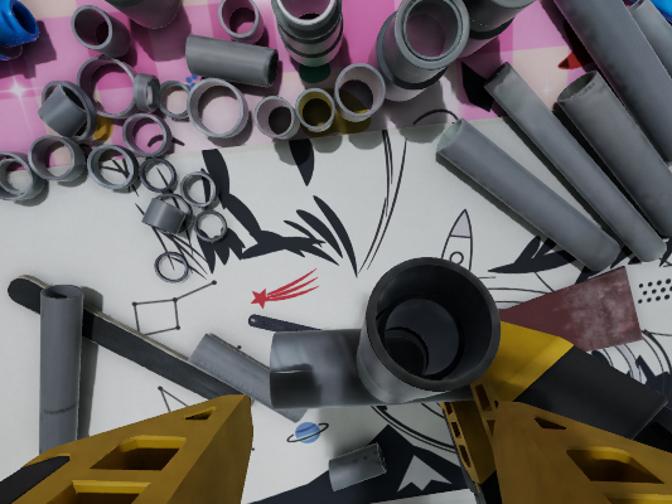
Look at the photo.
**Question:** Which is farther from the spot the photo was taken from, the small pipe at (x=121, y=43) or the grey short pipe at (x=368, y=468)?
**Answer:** grey short pipe

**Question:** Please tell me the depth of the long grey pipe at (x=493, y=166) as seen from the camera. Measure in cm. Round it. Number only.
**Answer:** 24

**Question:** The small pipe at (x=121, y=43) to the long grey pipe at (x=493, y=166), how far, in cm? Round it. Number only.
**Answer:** 23

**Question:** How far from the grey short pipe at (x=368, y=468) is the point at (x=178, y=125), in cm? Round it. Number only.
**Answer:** 28

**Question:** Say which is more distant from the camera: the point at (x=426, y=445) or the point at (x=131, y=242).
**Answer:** point at (x=426, y=445)

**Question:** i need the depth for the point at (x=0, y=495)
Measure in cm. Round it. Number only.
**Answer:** 6

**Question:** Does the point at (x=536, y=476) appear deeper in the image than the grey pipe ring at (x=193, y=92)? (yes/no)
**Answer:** no

